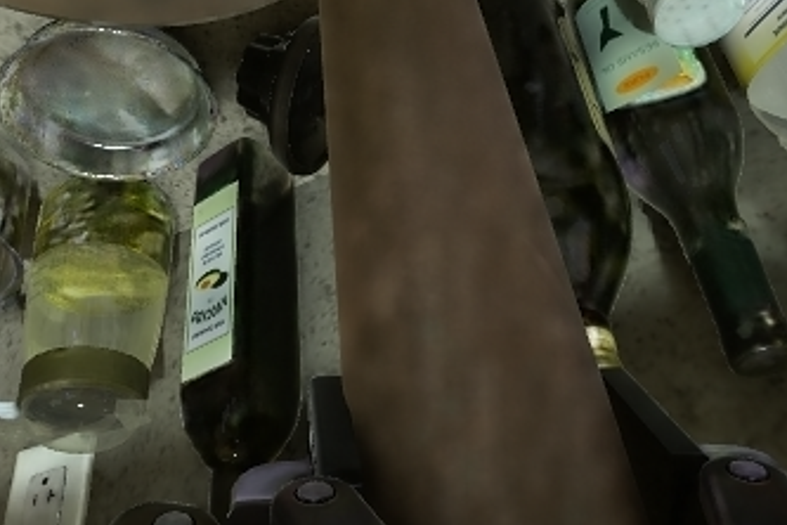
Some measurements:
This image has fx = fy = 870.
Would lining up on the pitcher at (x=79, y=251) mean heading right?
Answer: no
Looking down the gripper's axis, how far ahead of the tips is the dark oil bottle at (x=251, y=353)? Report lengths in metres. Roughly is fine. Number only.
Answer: 0.32
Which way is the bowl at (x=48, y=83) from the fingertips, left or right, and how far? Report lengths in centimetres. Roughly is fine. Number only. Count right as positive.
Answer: -18
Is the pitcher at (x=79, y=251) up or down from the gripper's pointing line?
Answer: down
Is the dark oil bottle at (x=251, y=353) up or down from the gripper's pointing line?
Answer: down
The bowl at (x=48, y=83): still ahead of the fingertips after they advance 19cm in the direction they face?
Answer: yes
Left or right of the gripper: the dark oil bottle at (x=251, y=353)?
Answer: left
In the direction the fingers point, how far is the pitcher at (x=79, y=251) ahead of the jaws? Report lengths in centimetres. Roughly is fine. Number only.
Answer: 40
